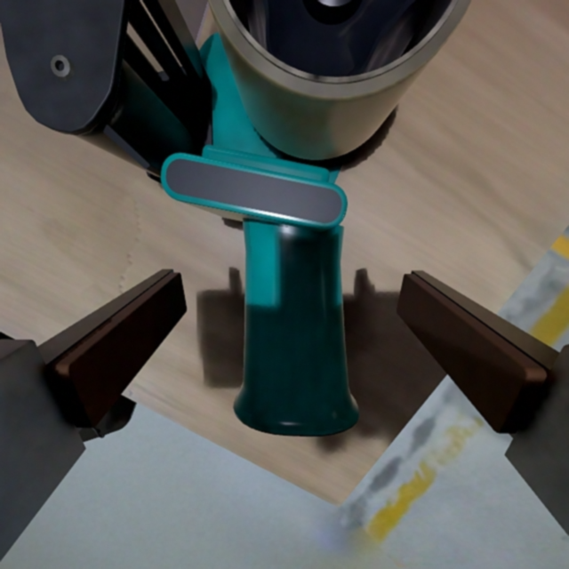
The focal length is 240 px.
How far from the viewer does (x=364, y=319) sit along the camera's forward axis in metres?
0.165

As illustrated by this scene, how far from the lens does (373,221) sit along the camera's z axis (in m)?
0.154

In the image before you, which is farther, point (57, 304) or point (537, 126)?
point (57, 304)

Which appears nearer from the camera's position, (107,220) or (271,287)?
(271,287)

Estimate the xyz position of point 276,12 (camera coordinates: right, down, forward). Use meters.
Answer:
(-0.003, -0.095, 0.085)

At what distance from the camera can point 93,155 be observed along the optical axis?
15.0cm

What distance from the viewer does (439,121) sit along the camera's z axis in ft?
0.470

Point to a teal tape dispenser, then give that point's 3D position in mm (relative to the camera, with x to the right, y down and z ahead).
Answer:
(235, 113), at (-29, -99, 140)

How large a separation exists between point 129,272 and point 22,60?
4.30 inches

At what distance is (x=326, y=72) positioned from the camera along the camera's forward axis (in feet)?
0.292

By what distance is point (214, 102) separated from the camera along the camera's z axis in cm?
14.0

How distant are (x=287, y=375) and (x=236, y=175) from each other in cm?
8.8

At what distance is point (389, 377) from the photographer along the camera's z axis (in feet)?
0.565

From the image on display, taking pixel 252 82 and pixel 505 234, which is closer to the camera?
pixel 252 82

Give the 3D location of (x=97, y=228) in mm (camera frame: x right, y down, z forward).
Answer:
(-122, -37, 158)

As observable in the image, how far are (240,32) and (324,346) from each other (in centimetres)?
11.9

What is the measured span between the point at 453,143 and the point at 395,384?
16.0 cm

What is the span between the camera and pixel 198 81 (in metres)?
0.132
